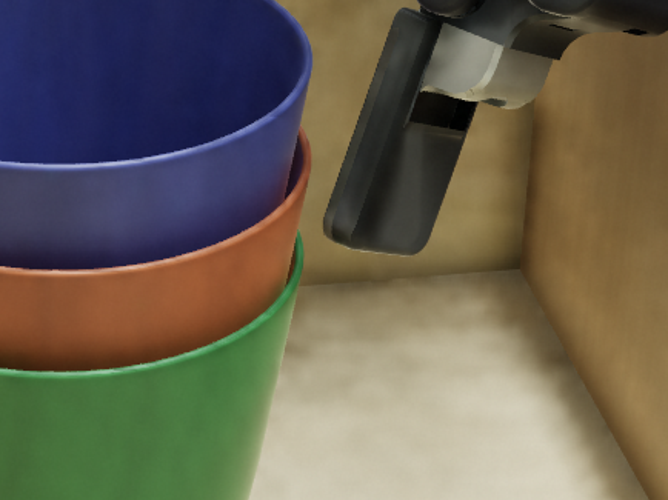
<question>Which is closer to where the photo was taken from, point (113, 8) or point (567, 339)?</question>
<answer>Point (113, 8).</answer>
<question>Estimate the real-world distance between point (567, 339) and point (113, 8). A rough figure will do.</question>
<answer>15 cm.</answer>
<question>Camera-to-point (487, 114) range? A rough figure will do.</question>
<answer>56 cm.</answer>
<question>Do you think point (333, 446) or point (420, 240) is closer to the camera?</question>
<answer>Point (420, 240).</answer>
<question>What's the as-the-crow-flies distance from point (420, 240) to point (333, 446)? A rough figure will do.</question>
<answer>11 cm.</answer>
